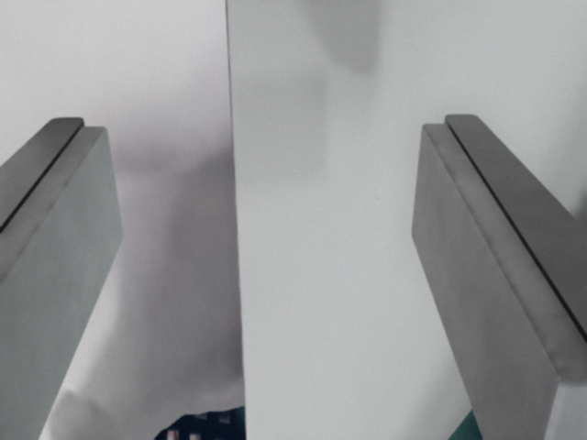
Could you estimate how far the spot at pixel (170, 379) is from the camera?
0.148 m.

Could you estimate how far the spot at pixel (71, 394) is from the camera?
0.147 m.

Could you estimate how far the spot at pixel (580, 37) is from the camera?
0.109 m.

